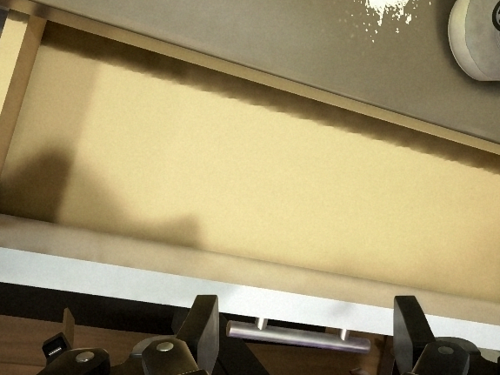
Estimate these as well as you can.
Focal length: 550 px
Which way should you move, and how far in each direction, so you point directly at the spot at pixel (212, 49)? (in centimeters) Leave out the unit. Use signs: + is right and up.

-5.3, 10.2

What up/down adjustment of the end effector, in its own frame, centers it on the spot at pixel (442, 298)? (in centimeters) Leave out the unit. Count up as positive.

-11.9

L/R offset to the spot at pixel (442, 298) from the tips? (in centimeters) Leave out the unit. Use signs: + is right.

12.6

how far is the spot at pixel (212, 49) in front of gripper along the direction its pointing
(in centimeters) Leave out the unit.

12.3

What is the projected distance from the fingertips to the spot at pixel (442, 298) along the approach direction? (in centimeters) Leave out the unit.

31.2

